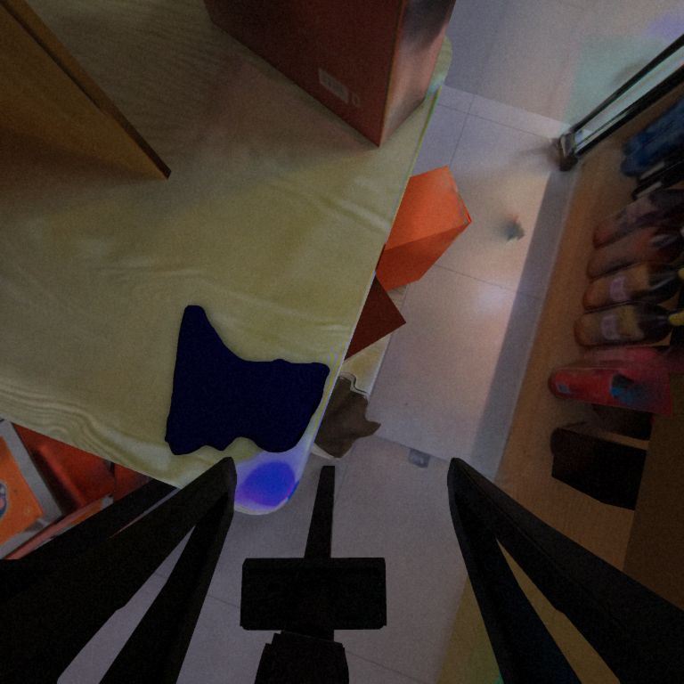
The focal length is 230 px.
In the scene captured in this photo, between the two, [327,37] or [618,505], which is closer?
[327,37]

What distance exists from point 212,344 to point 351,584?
1.272ft

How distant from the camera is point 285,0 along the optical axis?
24.0 cm

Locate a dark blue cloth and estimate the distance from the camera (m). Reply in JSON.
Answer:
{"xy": [207, 369], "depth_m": 0.269}

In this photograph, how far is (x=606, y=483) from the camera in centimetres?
52.0

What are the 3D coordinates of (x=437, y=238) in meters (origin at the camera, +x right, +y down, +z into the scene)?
(0.171, -0.186, 0.410)

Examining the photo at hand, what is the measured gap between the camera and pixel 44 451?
20.92 inches

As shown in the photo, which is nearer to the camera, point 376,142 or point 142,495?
point 376,142

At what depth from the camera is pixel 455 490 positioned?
0.285ft

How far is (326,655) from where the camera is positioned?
0.224 m

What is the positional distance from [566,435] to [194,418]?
0.878 meters

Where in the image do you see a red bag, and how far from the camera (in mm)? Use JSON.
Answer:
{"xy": [644, 386], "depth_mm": 487}

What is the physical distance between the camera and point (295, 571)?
33.1 centimetres

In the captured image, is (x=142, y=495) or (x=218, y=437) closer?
(x=218, y=437)

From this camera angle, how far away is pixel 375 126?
0.935 ft

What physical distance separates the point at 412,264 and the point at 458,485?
0.487 metres

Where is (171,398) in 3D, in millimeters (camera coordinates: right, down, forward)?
(-198, 66, 266)

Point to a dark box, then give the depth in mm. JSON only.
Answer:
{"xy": [581, 464], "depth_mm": 576}

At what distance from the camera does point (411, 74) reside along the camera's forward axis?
25.4 cm

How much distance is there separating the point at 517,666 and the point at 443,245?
1.657 feet
